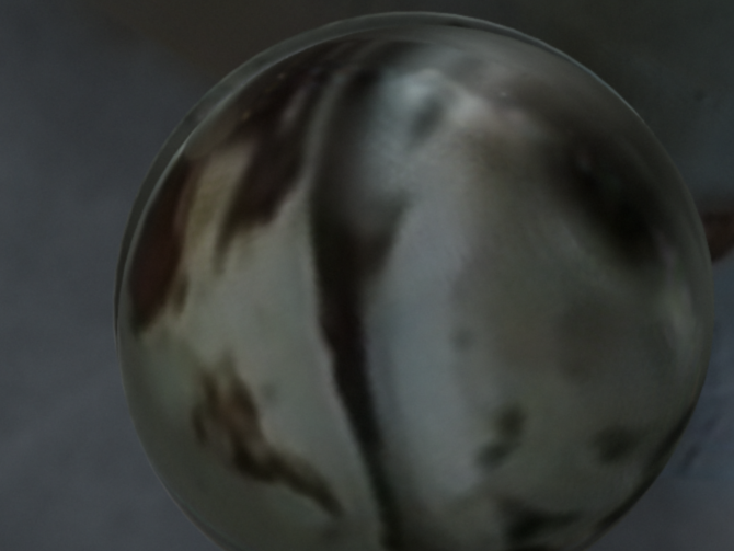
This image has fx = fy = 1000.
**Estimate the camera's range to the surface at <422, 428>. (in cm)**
Around 11.2 cm.

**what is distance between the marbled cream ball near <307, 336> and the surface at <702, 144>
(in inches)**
Around 6.6 in.

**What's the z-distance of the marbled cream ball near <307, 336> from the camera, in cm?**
Around 11.3 cm.

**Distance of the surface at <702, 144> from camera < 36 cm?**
Yes.

